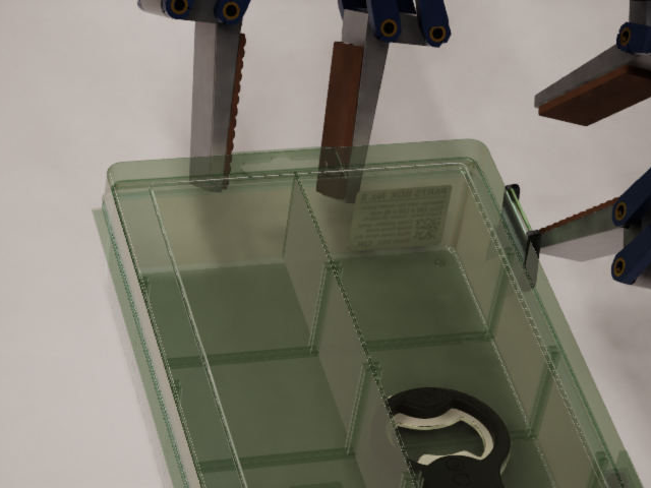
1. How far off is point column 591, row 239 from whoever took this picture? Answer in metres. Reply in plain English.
0.918 m from the camera.
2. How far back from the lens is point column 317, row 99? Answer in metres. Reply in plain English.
I'd estimate 1.049 m.
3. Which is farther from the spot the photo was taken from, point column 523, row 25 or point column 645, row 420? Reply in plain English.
That's point column 523, row 25.
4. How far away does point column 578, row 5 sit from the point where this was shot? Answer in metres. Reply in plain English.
Somewhere near 1.116 m.
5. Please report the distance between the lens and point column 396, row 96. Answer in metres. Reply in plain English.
Roughly 1.057 m.
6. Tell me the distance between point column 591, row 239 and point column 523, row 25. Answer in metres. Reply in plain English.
Roughly 0.202 m.
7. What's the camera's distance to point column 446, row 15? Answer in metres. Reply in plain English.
Its depth is about 0.967 m.
